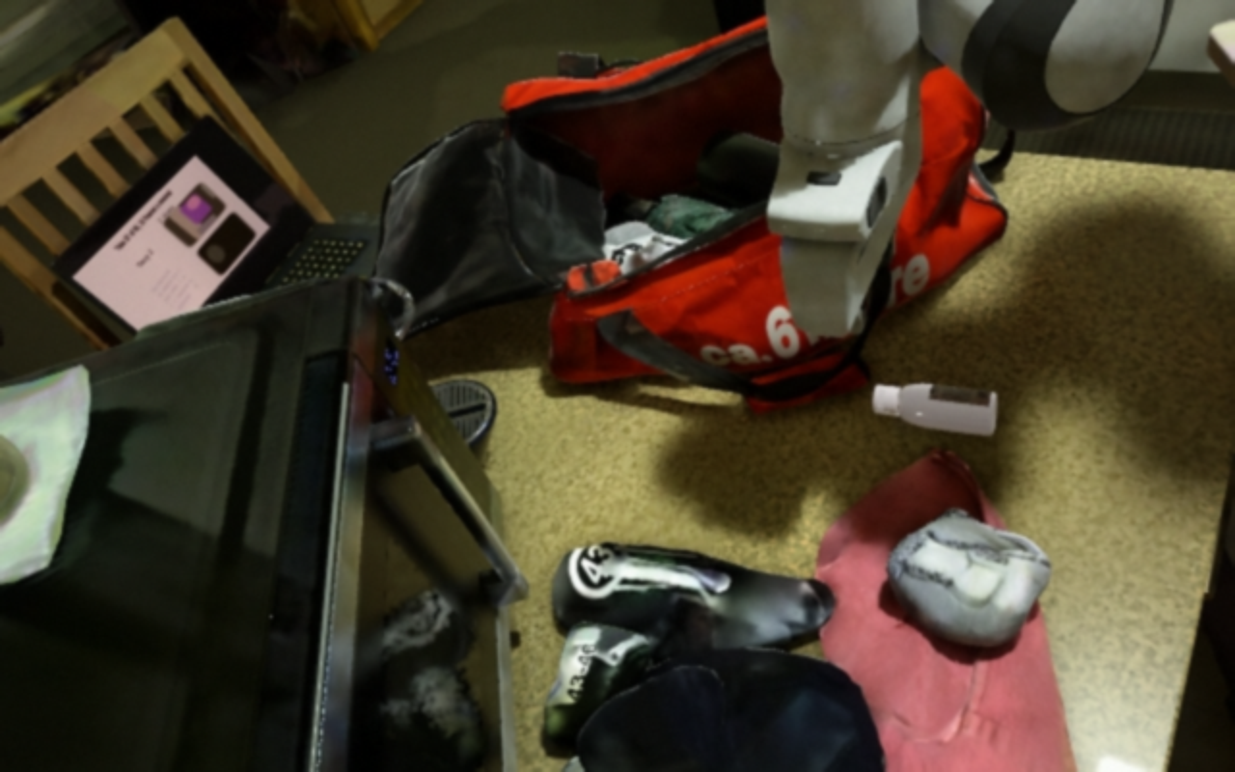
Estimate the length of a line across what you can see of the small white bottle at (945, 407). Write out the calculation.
True span: about 7.6 cm
Endpoints: (897, 402), (995, 414)
Apparent span = sqrt((995 - 897)^2 + (414 - 402)^2) = 99 px
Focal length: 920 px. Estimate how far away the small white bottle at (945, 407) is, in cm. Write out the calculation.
Distance from the camera = focal length * true span / apparent span = 920 * 7.6 / 99 = 70.6 cm
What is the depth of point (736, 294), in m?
0.81
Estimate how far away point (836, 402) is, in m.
0.82
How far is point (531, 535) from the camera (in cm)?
80.9
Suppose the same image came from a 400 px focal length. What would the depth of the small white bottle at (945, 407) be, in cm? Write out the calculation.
Distance from the camera = focal length * true span / apparent span = 400 * 7.6 / 99 = 30.7 cm
